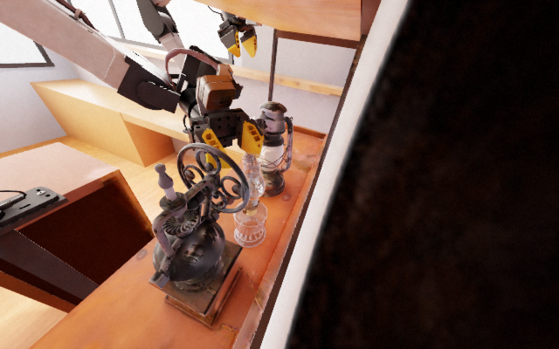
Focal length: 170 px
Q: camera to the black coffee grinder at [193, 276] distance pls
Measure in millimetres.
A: 186 millimetres
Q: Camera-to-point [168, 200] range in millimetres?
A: 159 millimetres
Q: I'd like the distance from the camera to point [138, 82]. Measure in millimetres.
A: 259 millimetres
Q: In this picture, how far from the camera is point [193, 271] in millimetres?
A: 186 millimetres
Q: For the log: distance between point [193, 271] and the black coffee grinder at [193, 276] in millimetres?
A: 5 millimetres
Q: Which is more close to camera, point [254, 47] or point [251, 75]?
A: point [254, 47]
